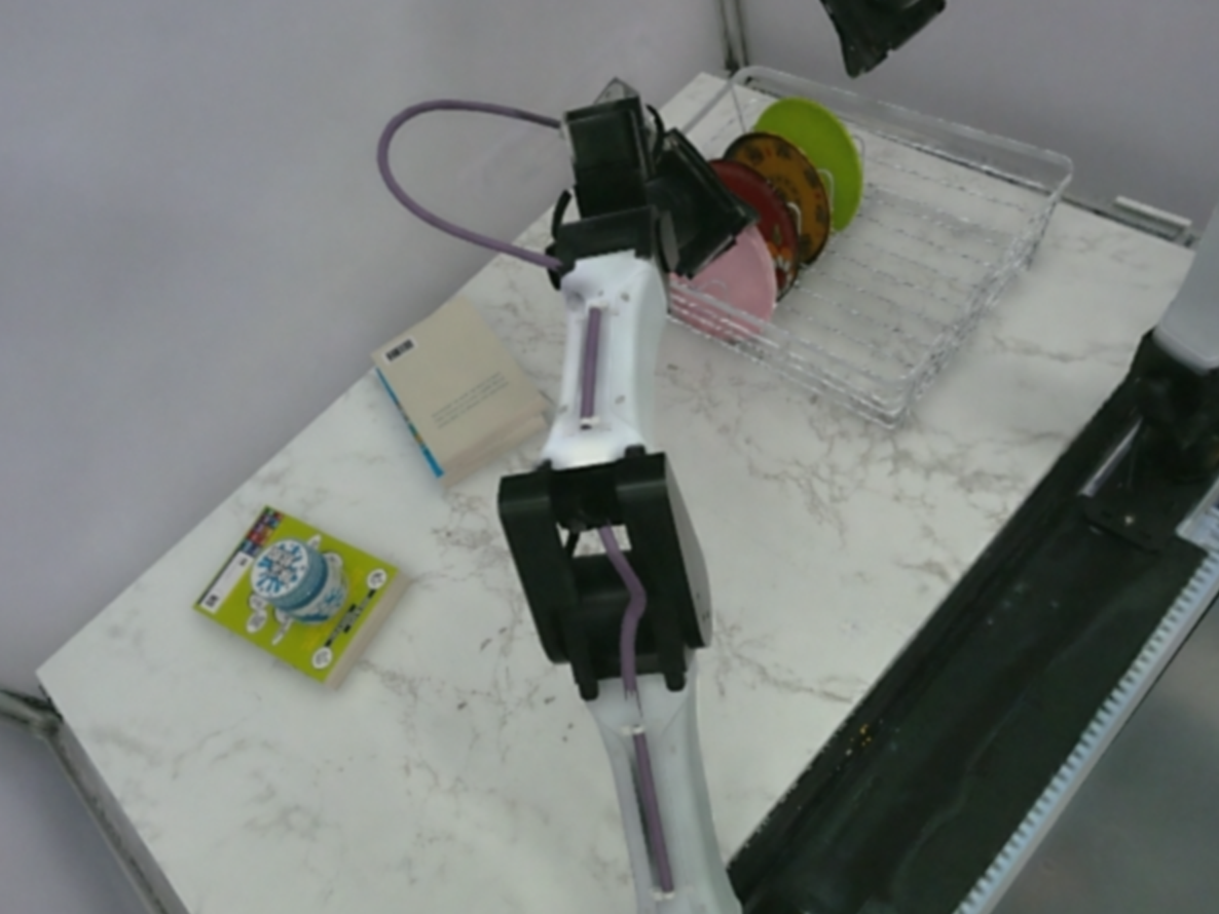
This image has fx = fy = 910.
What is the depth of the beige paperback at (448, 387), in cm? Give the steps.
Real size ≈ 12.9 cm
Edges: (407, 415), (506, 350)
Size in pixels = sqrt((506 - 407)^2 + (415 - 350)^2) = 118 px
Distance = focal length * real size / size in pixels = 910 * 12.9 / 118 = 99.5 cm
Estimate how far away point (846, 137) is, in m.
0.934
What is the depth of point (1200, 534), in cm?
77.0
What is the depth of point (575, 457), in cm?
48.4
